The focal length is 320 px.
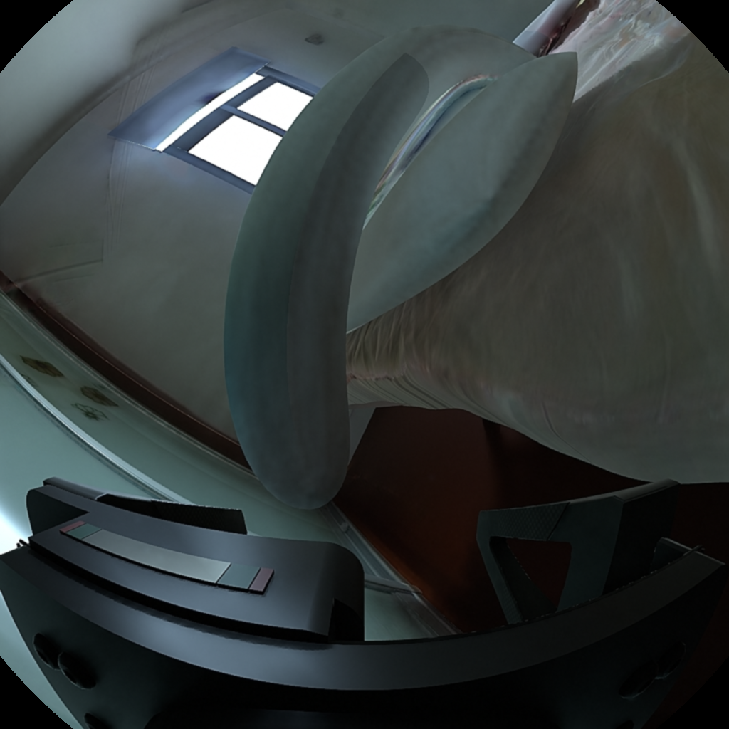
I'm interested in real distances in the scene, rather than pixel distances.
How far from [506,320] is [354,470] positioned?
1301 millimetres

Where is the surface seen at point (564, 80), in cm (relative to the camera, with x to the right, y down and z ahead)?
(11.2, -15.8, 10.3)

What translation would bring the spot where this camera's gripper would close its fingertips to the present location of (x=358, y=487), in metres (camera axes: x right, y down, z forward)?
(-0.023, 0.424, 1.105)

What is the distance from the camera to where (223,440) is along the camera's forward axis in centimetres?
126.5

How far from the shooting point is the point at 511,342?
0.438ft

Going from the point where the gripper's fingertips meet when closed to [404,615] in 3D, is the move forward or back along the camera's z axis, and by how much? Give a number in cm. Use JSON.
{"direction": "forward", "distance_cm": 33.4}

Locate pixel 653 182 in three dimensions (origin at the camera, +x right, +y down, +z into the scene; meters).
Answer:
(0.093, -0.058, 0.061)

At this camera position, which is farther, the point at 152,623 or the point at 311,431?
the point at 311,431

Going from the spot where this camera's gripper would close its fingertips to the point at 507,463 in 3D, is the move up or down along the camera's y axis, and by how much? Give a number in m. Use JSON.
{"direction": "down", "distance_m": 0.144}

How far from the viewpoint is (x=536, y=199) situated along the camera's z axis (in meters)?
0.132

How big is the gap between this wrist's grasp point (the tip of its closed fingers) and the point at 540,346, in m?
0.103

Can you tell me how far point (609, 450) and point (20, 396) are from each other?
76.4 cm

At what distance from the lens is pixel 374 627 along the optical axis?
36.9cm

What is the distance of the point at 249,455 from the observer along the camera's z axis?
0.104 metres

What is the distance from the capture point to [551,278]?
11.2cm

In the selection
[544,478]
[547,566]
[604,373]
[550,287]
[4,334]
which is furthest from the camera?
[4,334]

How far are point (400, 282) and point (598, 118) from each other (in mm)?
144

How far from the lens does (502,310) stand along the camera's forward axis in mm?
142

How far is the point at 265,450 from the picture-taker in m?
0.100

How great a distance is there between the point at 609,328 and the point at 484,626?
583 millimetres

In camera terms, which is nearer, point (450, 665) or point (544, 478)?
point (450, 665)

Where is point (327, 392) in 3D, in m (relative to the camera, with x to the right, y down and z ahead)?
(-0.012, 0.009, 0.107)

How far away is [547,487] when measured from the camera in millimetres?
484

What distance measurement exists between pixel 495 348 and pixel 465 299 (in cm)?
4.0

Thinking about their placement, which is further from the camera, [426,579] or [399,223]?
[426,579]

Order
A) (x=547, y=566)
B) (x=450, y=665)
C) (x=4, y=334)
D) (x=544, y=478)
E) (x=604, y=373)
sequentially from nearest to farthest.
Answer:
(x=450, y=665) → (x=604, y=373) → (x=547, y=566) → (x=544, y=478) → (x=4, y=334)

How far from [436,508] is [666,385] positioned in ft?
2.512
